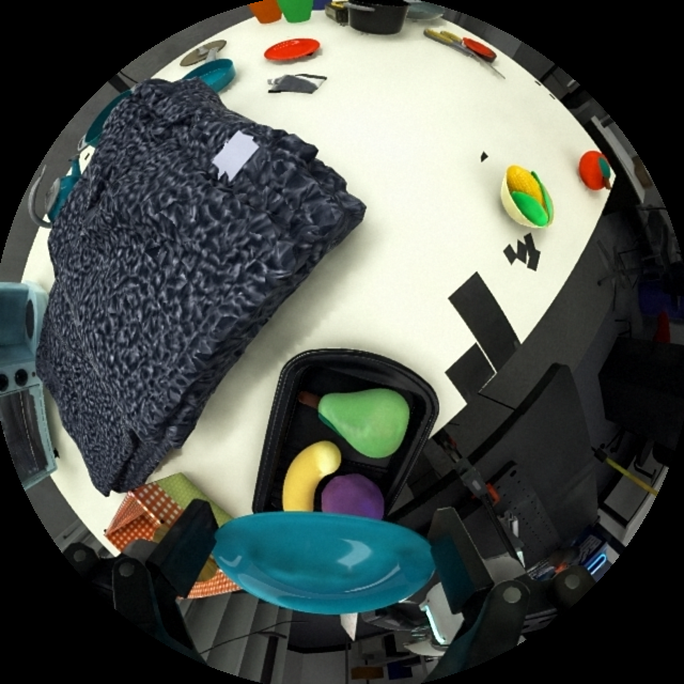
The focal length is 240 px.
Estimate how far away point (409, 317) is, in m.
0.232
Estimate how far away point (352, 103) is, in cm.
20.4
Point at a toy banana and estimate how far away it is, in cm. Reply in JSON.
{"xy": [317, 457], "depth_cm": 19.7}
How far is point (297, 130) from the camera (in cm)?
21.0
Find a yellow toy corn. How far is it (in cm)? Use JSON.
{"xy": [522, 185], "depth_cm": 16.9}
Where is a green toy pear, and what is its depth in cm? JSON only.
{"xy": [388, 414], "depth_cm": 18.1}
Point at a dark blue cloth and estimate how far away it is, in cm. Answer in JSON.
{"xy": [174, 214], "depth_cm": 13.4}
